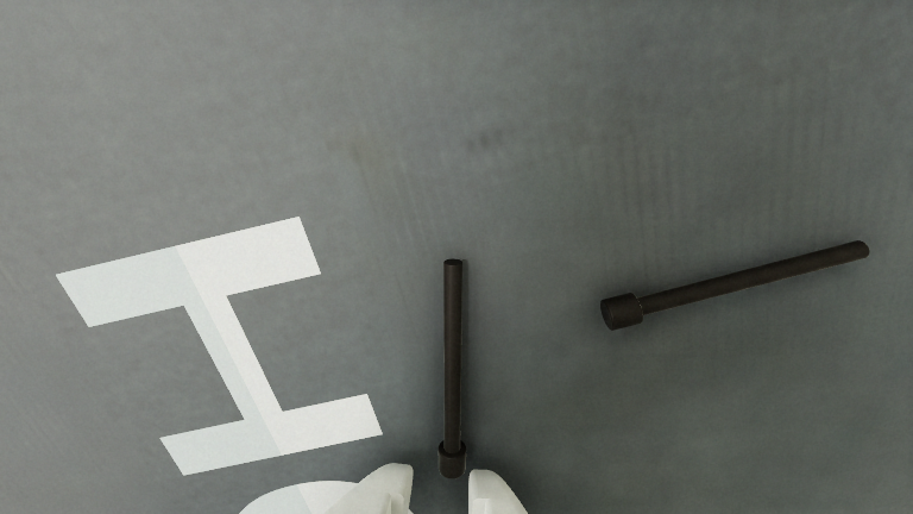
Can you tell me the distance from the gripper's fingers to the surface at <852, 481>? Reply in plain English.
Answer: Straight-line range from the fingertips to the surface at <852, 481>: 95 millimeters.
In the wrist image, what vertical offset does the surface at <898, 471> have from the end effector's pointing axis? Use a full sentence.
Answer: From the hand camera's perspective, the surface at <898, 471> is offset from the gripper centerline by 7 millimeters down.
How far must the end effector move forward until its tips are level with the surface at <898, 471>? Use a full sentence.
Answer: The surface at <898, 471> lies ahead of the gripper tips, along the gripper axis, by 5 millimeters.
How would the gripper need to translate, in its own coordinates, for its tips to touch the surface at <843, 484>? Use a full sentence.
Answer: Relative to the jaws and in their own frame, the surface at <843, 484> is 92 millimeters right, 10 millimeters down and 5 millimeters forward.
Can you confirm the surface at <898, 471> lies to the right of the end effector?
Answer: yes
